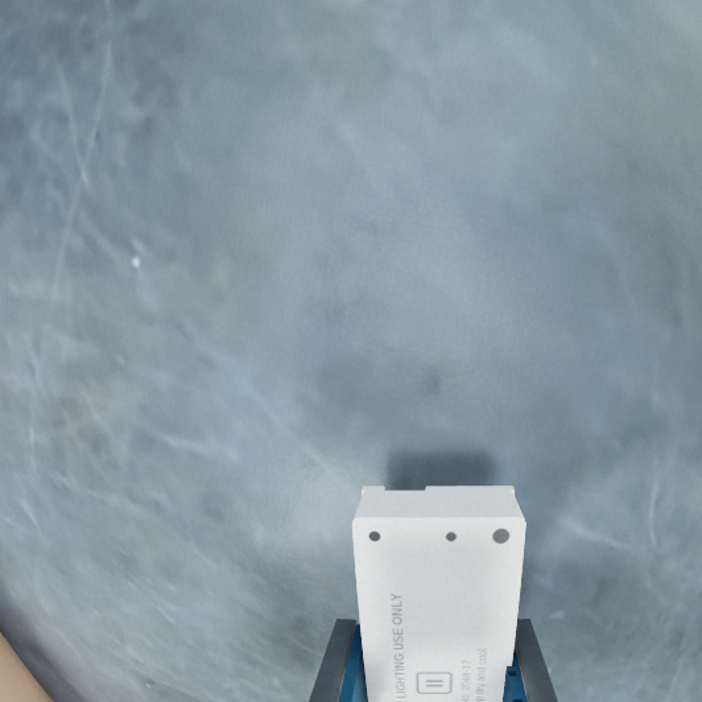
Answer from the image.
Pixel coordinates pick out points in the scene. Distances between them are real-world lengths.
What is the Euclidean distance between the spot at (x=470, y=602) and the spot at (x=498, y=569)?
1.1 centimetres
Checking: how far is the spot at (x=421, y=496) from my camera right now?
10.5 centimetres
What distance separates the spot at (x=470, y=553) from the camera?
9.2 centimetres
